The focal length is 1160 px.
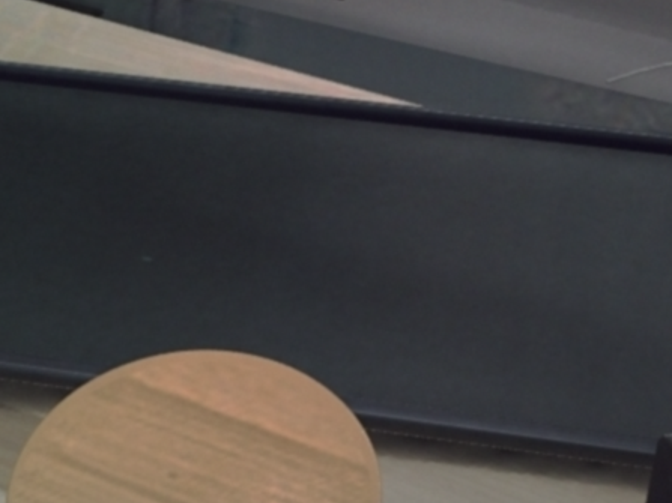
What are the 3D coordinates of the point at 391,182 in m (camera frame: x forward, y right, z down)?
(0.519, 0.025, -0.031)

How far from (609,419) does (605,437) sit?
0.56 inches

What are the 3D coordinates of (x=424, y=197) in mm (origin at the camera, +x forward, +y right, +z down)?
(512, 39, -24)

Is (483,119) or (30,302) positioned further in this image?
(483,119)

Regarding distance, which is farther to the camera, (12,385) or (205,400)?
(12,385)

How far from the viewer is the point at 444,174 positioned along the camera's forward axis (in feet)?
1.72

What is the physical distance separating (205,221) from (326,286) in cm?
6.5

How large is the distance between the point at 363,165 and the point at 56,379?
7.17 inches

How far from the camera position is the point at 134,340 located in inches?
17.07

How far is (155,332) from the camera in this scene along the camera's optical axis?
0.44 meters

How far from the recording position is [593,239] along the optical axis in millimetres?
494

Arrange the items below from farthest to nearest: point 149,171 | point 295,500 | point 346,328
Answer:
point 149,171, point 346,328, point 295,500

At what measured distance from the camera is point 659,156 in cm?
54.5

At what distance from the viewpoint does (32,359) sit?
417 millimetres

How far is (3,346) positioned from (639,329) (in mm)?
243

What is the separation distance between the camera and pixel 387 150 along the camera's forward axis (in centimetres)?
53.8

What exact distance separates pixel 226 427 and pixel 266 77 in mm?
398

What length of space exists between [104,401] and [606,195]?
343 millimetres

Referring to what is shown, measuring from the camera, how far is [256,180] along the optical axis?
0.52m

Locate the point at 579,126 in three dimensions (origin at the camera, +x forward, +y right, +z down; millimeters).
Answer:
(544, 114, -58)

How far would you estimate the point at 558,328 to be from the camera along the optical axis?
450 millimetres

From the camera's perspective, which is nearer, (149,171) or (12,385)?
(12,385)

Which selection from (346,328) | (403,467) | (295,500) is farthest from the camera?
(346,328)
